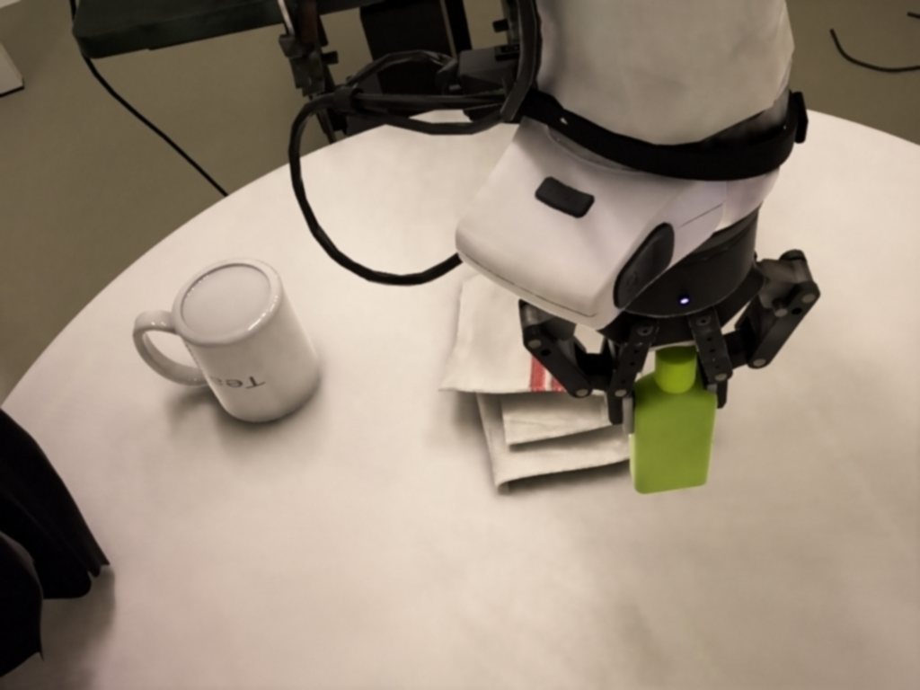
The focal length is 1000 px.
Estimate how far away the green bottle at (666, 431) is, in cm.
52.5
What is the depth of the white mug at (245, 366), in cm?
73.6
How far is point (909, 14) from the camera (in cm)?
204.4
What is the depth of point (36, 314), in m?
1.96
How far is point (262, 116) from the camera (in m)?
2.22
